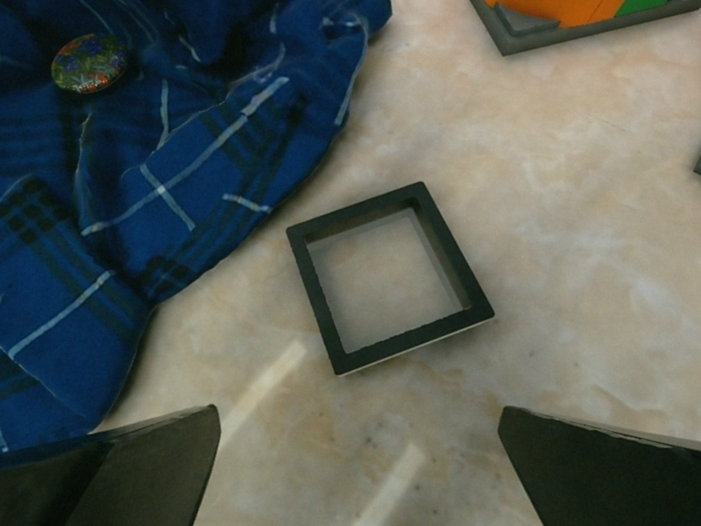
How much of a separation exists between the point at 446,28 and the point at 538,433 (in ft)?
0.79

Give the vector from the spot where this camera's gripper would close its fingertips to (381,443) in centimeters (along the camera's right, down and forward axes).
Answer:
(1.0, 3.5, 4.3)

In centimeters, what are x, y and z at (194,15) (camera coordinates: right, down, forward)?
(-7.5, -11.9, 15.3)

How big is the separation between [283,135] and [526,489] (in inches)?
6.35

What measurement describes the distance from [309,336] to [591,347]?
0.414 ft

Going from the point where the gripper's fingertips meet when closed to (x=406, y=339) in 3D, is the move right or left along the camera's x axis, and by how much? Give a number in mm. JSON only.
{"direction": "right", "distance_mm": 20}

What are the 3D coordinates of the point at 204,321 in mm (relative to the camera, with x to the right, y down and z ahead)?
(-73, 29, 159)

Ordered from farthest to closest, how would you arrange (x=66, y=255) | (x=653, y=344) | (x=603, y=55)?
(x=603, y=55) → (x=653, y=344) → (x=66, y=255)

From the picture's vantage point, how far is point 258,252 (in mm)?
171

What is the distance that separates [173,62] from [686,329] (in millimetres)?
287

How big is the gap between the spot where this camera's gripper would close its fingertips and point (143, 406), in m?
0.11

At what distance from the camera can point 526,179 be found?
187 mm

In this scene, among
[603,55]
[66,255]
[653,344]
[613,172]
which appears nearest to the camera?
[66,255]

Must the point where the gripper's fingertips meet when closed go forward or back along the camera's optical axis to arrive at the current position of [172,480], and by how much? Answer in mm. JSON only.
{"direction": "back", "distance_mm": 28}

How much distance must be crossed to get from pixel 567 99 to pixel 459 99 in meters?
0.06

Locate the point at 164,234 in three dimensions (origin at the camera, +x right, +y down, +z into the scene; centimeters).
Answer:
(-9.1, -1.4, 15.4)

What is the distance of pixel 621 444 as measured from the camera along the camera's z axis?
66mm

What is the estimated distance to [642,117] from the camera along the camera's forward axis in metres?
0.20

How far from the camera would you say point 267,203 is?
16.1 cm

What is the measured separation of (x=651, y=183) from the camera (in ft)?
0.61

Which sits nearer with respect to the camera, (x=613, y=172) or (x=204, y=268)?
(x=204, y=268)

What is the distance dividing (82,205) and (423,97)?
0.638 ft

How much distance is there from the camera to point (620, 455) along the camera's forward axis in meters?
0.07

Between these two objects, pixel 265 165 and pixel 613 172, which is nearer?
pixel 265 165

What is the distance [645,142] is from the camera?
19.5 centimetres

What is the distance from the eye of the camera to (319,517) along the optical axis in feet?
0.44

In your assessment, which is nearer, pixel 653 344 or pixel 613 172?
pixel 653 344
